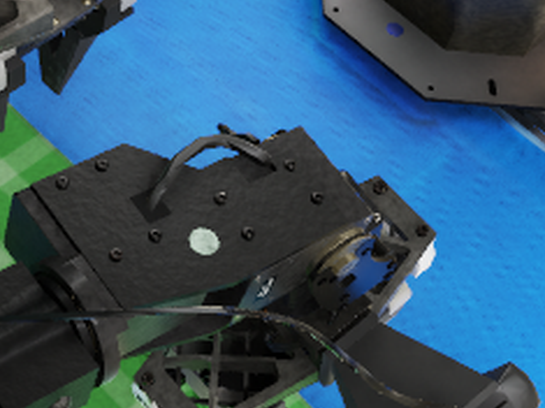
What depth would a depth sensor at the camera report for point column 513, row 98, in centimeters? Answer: Relative to the camera, point column 513, row 98 sits at a depth of 80.3 cm.
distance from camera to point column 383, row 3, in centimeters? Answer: Looking through the camera, point column 383, row 3 is about 82.6 cm away.
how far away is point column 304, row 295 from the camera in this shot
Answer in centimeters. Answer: The distance between the camera and point column 304, row 295 comes out to 52.8 cm.
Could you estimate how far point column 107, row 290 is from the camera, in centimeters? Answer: The picture puts point column 107, row 290 at a depth of 41.4 cm.
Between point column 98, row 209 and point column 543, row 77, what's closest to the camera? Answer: Measured from the camera, the closer of point column 98, row 209 and point column 543, row 77 is point column 98, row 209.
